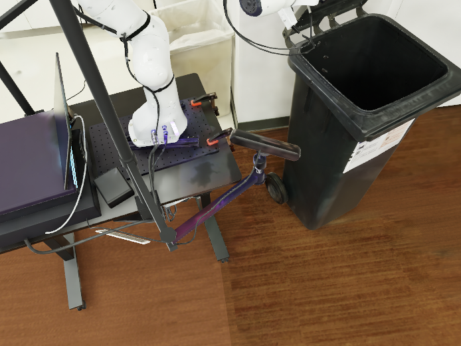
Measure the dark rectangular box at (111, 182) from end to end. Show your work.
Actual size ~ 11.9 cm
Opposite edges: (105, 172), (123, 201)
Size in pixels = sqrt((123 - 105)**2 + (201 - 172)**2) = 34 px
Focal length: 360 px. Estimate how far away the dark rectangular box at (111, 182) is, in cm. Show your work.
Distance = focal length * actual size / size in pixels = 360 * 11.9 / 34 = 126.0 cm
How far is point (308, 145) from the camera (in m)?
1.59
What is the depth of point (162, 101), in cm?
120.4
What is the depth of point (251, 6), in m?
0.89
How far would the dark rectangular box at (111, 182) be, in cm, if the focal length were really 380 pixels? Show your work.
Distance = focal length * actual size / size in pixels = 380 * 11.9 / 34 = 133.0 cm
